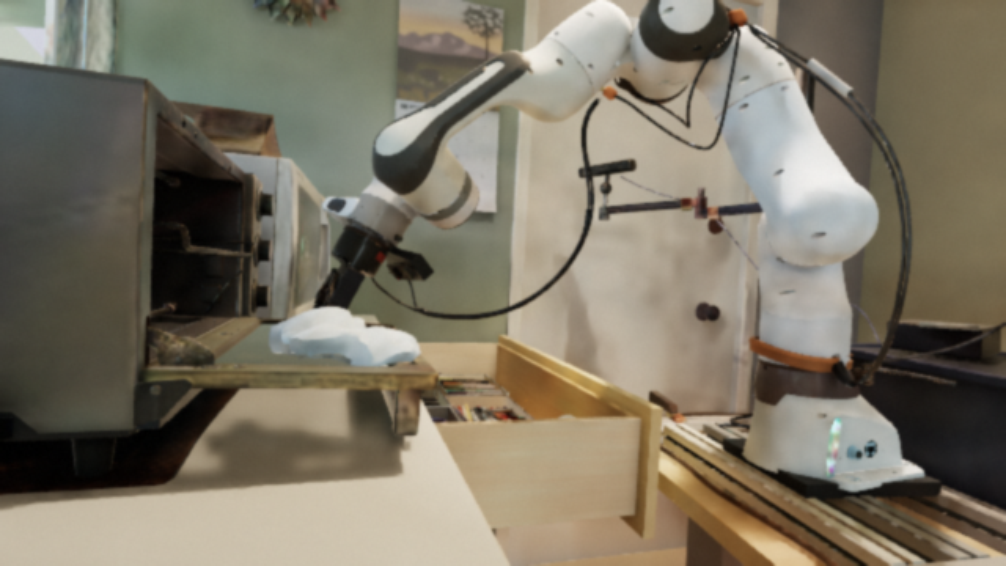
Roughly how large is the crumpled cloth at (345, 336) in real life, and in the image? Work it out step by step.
Real size ≈ 12.5 cm
Endpoints: (270, 328), (417, 344)
Size in the image = √((417 - 270)² + (344 - 328)²) = 148 px
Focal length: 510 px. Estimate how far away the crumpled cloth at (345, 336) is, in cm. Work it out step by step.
Depth = focal length × real size / size in the image = 510 × 12.5 / 148 = 43.1 cm
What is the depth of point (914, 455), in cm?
72.7
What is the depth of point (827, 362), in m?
0.661
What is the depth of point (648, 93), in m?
0.792
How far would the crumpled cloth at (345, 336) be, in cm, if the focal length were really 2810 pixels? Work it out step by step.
Depth = focal length × real size / size in the image = 2810 × 12.5 / 148 = 237.3 cm
